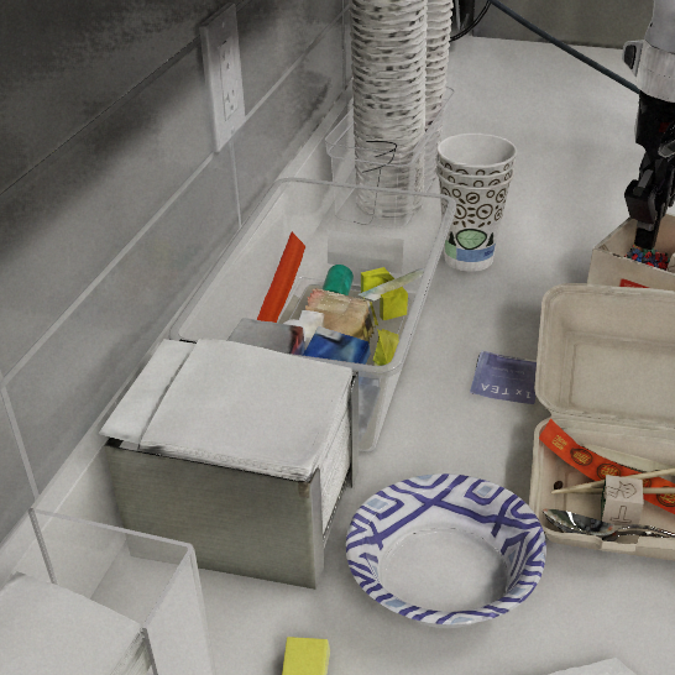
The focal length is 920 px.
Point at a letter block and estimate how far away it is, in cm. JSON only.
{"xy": [616, 508], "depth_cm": 75.7}
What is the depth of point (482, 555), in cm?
74.3
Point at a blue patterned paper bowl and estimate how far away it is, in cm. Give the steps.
Pixel: (456, 563)
Opposite edges: (346, 550), (546, 550)
Apparent size = 546 - 346 = 200 px
Actual size: about 15.0 cm
Distance = focal length * actual size / apparent size = 920 * 15.0 / 200 = 69.0 cm
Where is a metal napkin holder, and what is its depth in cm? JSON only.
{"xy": [230, 538], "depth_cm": 70.0}
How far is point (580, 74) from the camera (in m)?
1.613
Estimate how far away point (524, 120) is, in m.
1.450
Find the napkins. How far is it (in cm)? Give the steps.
Pixel: (297, 406)
Opposite edges: (167, 392), (331, 425)
Apparent size = sqrt((331 - 167)^2 + (425 - 392)^2) = 167 px
Actual size: about 12.5 cm
Distance = focal length * actual size / apparent size = 920 * 12.5 / 167 = 68.9 cm
